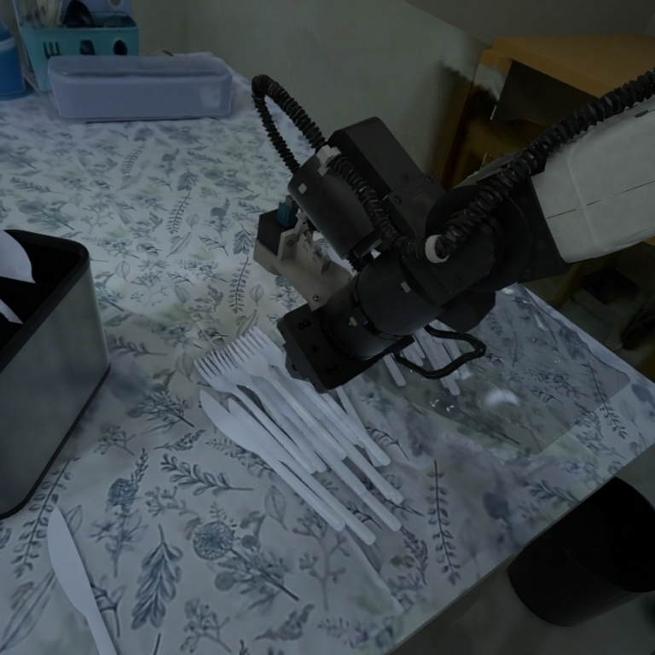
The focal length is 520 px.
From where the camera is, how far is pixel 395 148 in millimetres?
311

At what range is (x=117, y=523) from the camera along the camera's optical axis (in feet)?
1.276

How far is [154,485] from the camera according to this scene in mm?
415

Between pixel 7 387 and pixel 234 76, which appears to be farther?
pixel 234 76

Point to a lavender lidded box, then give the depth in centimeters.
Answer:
(113, 105), 88.3 centimeters

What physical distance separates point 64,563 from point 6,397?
12.4 cm

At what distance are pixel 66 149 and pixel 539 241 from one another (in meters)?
0.776

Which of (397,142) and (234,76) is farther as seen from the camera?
(234,76)

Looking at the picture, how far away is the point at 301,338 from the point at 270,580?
0.578 ft

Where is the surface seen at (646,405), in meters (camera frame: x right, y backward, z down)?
(0.345, -0.562, 0.084)

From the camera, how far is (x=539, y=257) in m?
0.245

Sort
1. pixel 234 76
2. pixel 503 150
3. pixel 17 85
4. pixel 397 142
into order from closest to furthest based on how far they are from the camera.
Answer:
pixel 397 142 → pixel 17 85 → pixel 234 76 → pixel 503 150

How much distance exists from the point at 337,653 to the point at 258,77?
1.233ft

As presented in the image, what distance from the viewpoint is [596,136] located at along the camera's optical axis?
0.215 m

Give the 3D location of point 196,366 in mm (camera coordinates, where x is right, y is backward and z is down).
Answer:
(-127, -503, 38)

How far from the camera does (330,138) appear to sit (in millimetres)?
303

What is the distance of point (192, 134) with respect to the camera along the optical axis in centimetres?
89.1

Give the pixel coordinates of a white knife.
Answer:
(210, 402)

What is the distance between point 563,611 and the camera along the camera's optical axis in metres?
1.037
